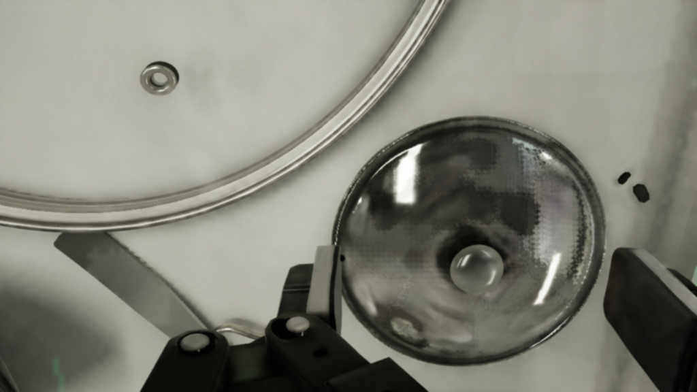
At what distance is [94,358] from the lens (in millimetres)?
213

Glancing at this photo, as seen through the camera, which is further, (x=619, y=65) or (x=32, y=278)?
(x=32, y=278)

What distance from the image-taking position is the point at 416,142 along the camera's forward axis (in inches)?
7.20

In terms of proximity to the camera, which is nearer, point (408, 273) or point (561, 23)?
point (561, 23)

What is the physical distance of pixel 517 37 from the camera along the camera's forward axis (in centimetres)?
17.3

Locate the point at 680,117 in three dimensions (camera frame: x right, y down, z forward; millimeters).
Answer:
(100, -24, 179)

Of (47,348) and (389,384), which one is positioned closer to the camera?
(389,384)

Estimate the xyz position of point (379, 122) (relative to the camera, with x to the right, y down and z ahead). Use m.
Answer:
(0.009, -0.023, 0.182)

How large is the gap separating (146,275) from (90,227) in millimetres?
27

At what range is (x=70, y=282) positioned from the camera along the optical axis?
20.3 cm

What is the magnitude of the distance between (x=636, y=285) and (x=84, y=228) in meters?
0.155

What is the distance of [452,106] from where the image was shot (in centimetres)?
18.0

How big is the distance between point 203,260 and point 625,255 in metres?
0.128

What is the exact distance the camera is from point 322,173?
18.8 centimetres

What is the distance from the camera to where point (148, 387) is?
0.098m

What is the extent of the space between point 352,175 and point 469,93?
44 millimetres

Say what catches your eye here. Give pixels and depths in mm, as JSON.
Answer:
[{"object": "steel utensil", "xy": [120, 273], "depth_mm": 200}]

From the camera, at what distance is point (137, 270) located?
0.199 metres
